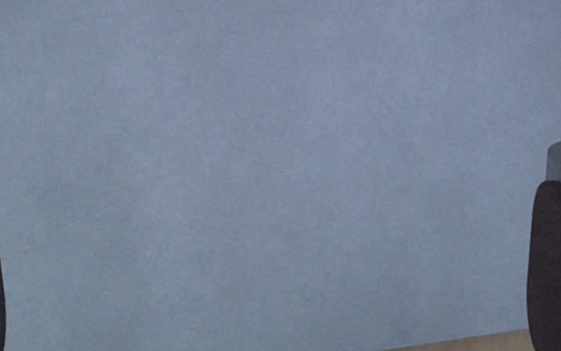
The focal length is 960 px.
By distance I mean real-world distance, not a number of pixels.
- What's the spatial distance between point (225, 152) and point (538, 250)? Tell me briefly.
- 21.2cm or so.
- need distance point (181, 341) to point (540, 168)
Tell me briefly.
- Approximately 16.1cm.
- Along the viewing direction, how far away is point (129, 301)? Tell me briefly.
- I'd say 37.7cm.
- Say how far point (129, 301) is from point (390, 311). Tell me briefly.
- It comes to 10.9cm.
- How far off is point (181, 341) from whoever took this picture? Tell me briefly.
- It's about 38.8cm away.
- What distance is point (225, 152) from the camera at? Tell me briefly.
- About 36.0cm from the camera.
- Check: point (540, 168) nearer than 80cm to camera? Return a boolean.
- true
